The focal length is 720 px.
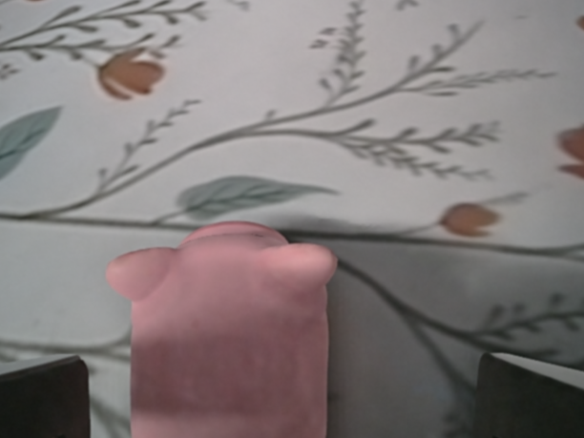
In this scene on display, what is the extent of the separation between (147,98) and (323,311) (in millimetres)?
80

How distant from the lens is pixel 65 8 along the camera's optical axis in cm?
18.6

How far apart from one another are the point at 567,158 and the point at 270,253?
77 mm

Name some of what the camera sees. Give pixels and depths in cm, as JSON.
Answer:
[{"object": "pink toy", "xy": [235, 324], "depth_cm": 10.4}]

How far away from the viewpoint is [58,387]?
0.096m

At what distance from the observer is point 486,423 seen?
0.100m

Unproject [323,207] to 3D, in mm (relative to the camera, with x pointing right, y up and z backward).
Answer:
(7, 2, -147)

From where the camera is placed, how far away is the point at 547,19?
0.573 feet

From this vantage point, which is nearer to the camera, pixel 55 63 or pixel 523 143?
pixel 523 143

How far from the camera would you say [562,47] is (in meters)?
0.169

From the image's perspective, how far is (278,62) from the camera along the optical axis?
17.1cm

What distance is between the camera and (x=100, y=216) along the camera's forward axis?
14.9 cm

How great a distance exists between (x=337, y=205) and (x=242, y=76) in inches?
1.70

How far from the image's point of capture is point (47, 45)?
0.179 metres

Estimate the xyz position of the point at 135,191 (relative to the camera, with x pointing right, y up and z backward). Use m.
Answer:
(-0.032, 0.006, -0.152)

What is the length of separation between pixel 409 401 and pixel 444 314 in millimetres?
18

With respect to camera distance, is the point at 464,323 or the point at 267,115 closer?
the point at 464,323
